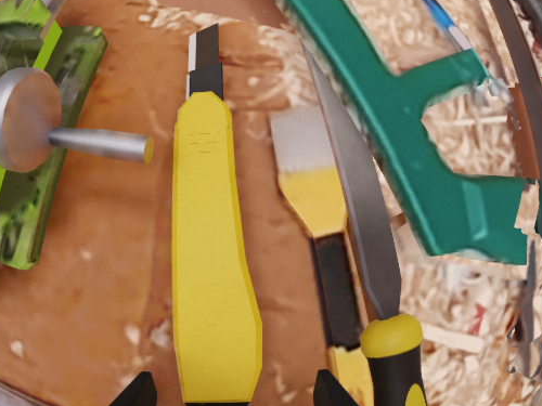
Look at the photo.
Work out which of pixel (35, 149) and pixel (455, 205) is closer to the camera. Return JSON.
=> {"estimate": "pixel (35, 149)"}
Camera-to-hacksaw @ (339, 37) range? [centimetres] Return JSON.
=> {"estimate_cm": 14.0}
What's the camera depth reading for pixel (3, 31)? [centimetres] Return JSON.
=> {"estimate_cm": 9.4}
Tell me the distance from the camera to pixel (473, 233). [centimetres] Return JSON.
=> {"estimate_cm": 13.4}
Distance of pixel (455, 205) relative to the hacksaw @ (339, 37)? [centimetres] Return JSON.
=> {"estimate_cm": 8.9}
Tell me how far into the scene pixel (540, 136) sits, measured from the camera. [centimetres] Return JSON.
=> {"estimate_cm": 14.2}
